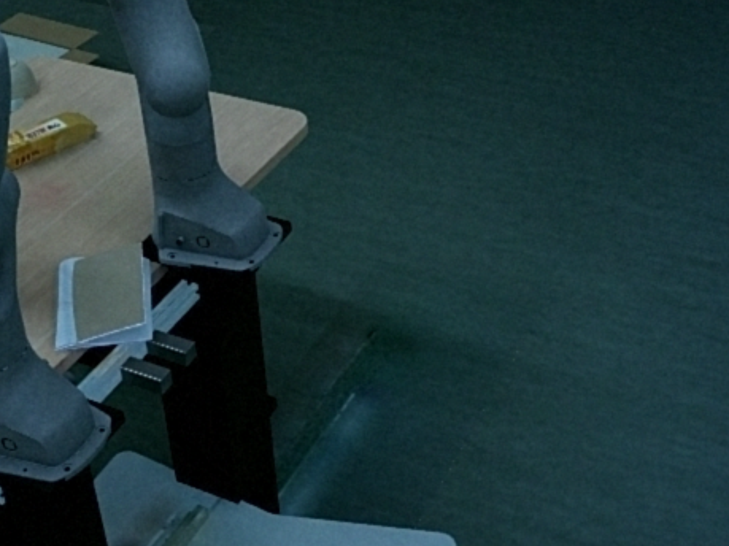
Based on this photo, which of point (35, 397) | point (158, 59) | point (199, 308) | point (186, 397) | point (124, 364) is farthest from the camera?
point (186, 397)

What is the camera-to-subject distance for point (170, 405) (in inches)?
89.98

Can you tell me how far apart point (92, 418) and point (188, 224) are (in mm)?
408

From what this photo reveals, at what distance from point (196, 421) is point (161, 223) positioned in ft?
1.468

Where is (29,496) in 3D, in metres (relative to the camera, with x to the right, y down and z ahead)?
(-0.464, 0.310, 1.713)

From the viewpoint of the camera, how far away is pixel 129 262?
2006 mm

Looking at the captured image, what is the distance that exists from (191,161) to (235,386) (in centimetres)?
47.7

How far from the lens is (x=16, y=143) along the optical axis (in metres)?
2.273

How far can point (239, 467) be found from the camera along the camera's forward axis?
233.1 cm

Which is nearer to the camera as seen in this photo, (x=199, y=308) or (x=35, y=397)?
(x=35, y=397)

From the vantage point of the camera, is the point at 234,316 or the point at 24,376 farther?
the point at 234,316

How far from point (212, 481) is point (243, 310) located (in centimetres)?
38.5

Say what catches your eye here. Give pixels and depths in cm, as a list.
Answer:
- golden snack package [61, 129]: 230.9 cm
- notebook [89, 300]: 194.7 cm

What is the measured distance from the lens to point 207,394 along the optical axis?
2217 millimetres

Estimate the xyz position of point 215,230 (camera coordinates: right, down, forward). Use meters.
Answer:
(-0.239, -0.067, 1.986)

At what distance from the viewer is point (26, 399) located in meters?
1.639

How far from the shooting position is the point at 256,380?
7.564 ft

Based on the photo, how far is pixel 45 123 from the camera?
2.328 metres
